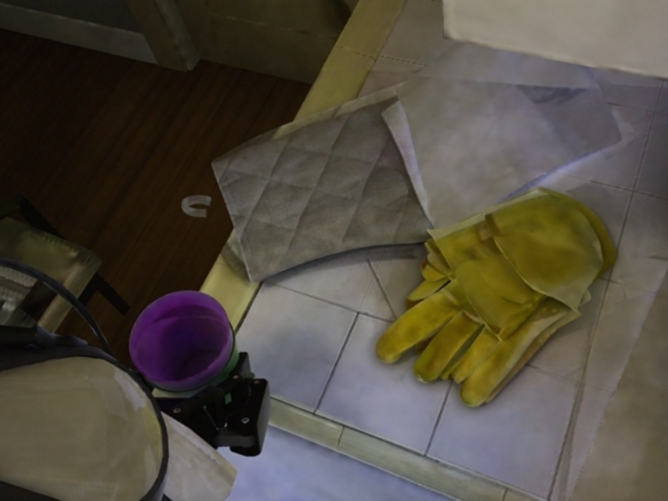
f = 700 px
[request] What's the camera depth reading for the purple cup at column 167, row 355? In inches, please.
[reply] 23.0
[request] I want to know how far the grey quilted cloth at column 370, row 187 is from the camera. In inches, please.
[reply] 29.0
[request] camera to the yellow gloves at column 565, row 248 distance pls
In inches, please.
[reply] 25.5
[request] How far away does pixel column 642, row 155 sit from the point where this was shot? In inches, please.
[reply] 28.9
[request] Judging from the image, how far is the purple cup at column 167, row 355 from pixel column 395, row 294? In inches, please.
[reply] 9.2
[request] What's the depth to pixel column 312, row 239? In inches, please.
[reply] 28.0
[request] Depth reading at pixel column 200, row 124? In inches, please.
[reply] 82.4
